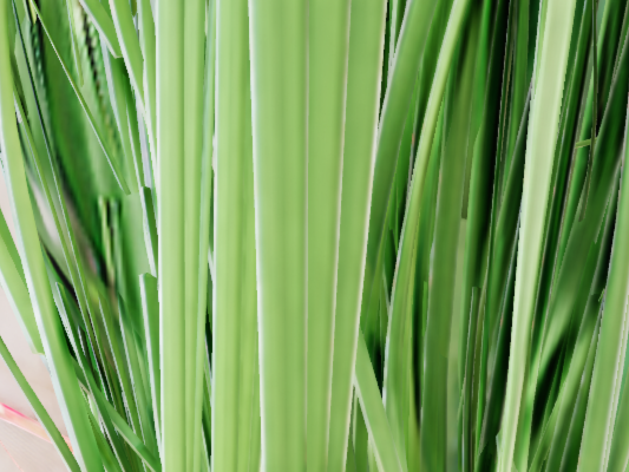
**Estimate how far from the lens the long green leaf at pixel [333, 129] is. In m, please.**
0.071 m.

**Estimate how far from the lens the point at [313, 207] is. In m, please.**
0.074 m.

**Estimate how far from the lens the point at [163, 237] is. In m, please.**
0.124 m.

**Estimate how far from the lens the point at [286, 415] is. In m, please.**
0.082 m.

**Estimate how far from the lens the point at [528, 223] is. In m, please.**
0.115 m.

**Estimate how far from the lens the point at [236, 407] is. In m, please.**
0.126 m.

